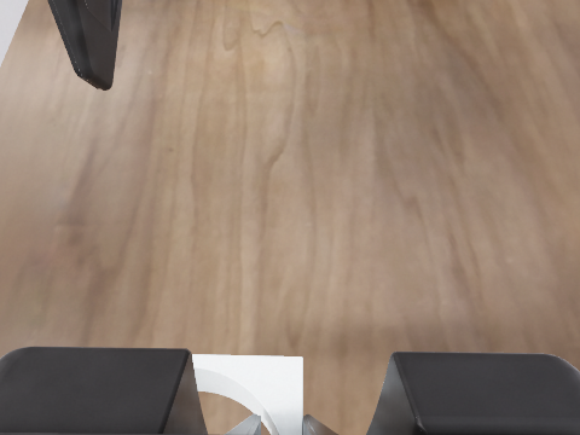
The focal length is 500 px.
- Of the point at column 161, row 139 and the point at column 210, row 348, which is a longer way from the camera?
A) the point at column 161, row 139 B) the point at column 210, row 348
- A
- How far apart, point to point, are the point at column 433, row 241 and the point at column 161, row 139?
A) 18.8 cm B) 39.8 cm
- A
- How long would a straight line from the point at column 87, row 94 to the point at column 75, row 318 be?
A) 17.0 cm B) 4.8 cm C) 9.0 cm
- A
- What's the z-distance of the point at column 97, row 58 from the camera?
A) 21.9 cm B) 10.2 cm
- B
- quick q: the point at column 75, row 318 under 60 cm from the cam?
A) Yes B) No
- A
